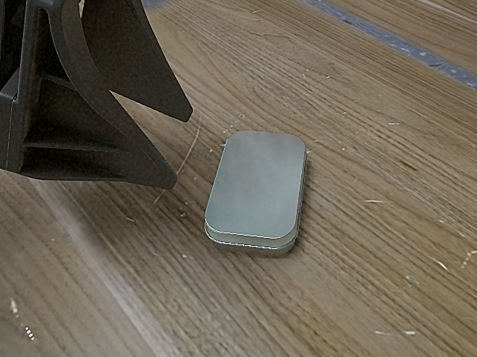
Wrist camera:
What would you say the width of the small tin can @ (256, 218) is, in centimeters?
6 cm
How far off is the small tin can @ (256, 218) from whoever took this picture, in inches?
11 in
